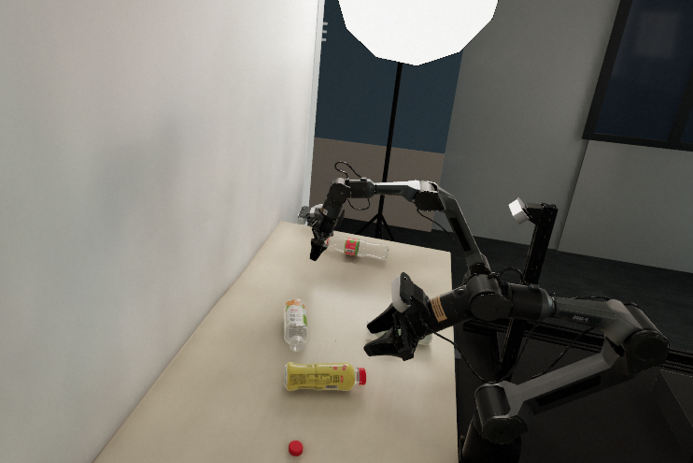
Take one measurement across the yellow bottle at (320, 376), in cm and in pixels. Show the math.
Real size ≈ 18.4 cm
Opposite edges: (283, 376), (361, 376)
Size in the image = 361 - 283 = 78 px
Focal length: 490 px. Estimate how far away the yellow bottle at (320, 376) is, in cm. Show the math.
Depth = focal length × real size / size in the image = 490 × 18.4 / 78 = 115.6 cm
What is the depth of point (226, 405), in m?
1.114
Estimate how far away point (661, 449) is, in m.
1.083
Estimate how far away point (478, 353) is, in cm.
143.1
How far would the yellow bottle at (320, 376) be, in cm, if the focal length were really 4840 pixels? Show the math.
Depth = focal length × real size / size in the image = 4840 × 18.4 / 78 = 1141.7 cm
